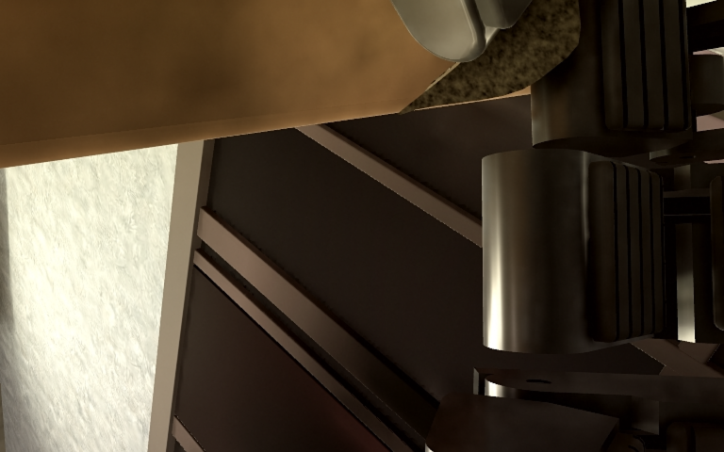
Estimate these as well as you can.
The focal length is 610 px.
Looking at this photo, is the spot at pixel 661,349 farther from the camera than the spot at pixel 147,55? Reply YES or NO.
YES

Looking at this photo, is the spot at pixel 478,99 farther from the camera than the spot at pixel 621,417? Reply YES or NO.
YES

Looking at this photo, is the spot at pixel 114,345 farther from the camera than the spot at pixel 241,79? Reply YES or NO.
YES

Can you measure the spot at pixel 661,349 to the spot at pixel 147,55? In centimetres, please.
47.6 centimetres

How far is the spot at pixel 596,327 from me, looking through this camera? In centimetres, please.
6.8 centimetres

